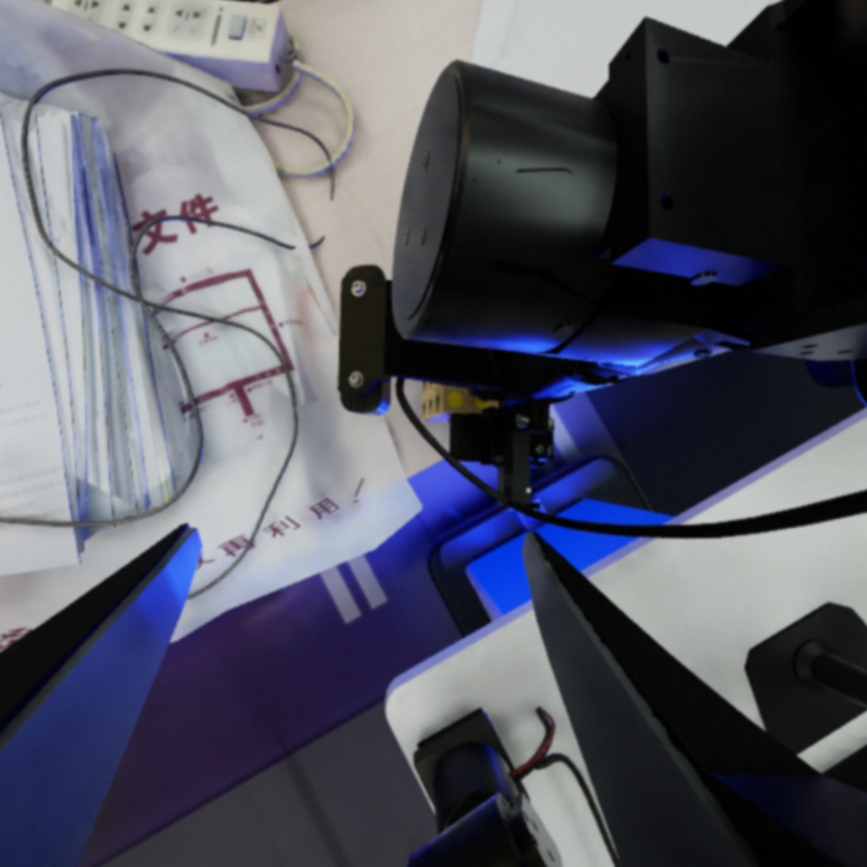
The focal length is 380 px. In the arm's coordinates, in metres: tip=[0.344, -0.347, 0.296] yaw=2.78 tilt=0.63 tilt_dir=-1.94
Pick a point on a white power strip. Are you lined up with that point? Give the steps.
White power strip: pixel (198, 37)
Going straight down, the gripper lands at: (377, 484)
Offset right in the picture ~ -0.155 m
Offset up in the picture ~ 0.369 m
Picture right, in the arm's axes = (cos(yaw), sin(yaw)) = (cos(2.78), sin(2.78)) = (-0.935, 0.354)
Picture up, in the arm's axes = (-sin(yaw), cos(yaw)) = (-0.354, -0.935)
Move = offset right * picture right + offset up * picture up = -0.155 * (-0.935, 0.354) + 0.369 * (-0.354, -0.935) = (0.014, -0.400) m
New position = tip + move = (0.344, -0.347) + (0.014, -0.400) = (0.358, -0.747) m
Length of the move = sqrt(0.014**2 + (-0.400)**2) = 0.400 m
Lined up (within 0.02 m)? 0.400 >= 0.02, so no
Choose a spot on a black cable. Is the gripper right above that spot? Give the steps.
Black cable: pixel (129, 71)
Going straight down, the gripper lands at: (377, 484)
Offset right in the picture ~ -0.186 m
Offset up in the picture ~ 0.303 m
Picture right, in the arm's axes = (cos(yaw), sin(yaw)) = (cos(2.78), sin(2.78)) = (-0.935, 0.354)
Picture up, in the arm's axes = (-sin(yaw), cos(yaw)) = (-0.354, -0.935)
Move = offset right * picture right + offset up * picture up = -0.186 * (-0.935, 0.354) + 0.303 * (-0.354, -0.935) = (0.067, -0.349) m
New position = tip + move = (0.344, -0.347) + (0.067, -0.349) = (0.411, -0.696) m
Length of the move = sqrt(0.067**2 + (-0.349)**2) = 0.355 m
Lined up (within 0.02 m)? 0.355 >= 0.02, so no
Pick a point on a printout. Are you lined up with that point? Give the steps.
Printout: pixel (90, 326)
Going straight down, the gripper lands at: (377, 484)
Offset right in the picture ~ -0.207 m
Offset up in the picture ~ 0.114 m
Picture right, in the arm's axes = (cos(yaw), sin(yaw)) = (cos(2.78), sin(2.78)) = (-0.935, 0.354)
Picture up, in the arm's axes = (-sin(yaw), cos(yaw)) = (-0.354, -0.935)
Move = offset right * picture right + offset up * picture up = -0.207 * (-0.935, 0.354) + 0.114 * (-0.354, -0.935) = (0.153, -0.180) m
New position = tip + move = (0.344, -0.347) + (0.153, -0.180) = (0.497, -0.527) m
Length of the move = sqrt(0.153**2 + (-0.180)**2) = 0.236 m
Lined up (within 0.02 m)? 0.236 >= 0.02, so no
